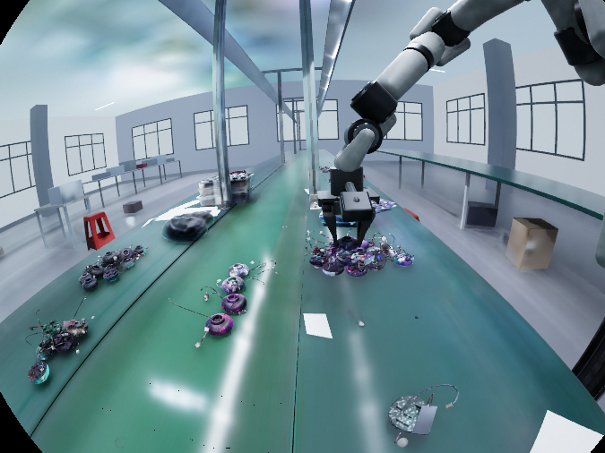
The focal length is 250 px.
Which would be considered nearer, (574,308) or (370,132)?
(370,132)

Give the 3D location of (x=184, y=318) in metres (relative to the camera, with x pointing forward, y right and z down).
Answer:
(0.348, -0.190, 0.147)

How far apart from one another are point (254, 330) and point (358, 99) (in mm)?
377

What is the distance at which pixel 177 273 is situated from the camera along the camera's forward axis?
48.6 centimetres

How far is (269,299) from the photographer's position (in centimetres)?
39.8

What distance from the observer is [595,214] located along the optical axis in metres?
0.633

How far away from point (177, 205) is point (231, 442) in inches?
44.38

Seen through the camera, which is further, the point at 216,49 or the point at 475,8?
the point at 216,49

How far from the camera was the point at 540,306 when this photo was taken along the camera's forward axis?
108.2 centimetres

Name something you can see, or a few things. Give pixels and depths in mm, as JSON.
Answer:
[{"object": "black bag", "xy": [185, 227], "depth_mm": 661}, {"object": "small white card", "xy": [317, 323], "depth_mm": 333}]

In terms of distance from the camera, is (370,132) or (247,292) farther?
(247,292)

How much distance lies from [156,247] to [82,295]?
0.270 metres

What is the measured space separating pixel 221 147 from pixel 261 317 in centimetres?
75.3

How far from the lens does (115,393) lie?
19.4 centimetres

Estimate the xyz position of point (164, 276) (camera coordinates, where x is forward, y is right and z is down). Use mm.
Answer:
(474, -298, 108)

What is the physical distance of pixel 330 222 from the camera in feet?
1.333

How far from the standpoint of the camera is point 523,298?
1.211m

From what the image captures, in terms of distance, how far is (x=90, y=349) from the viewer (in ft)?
0.820
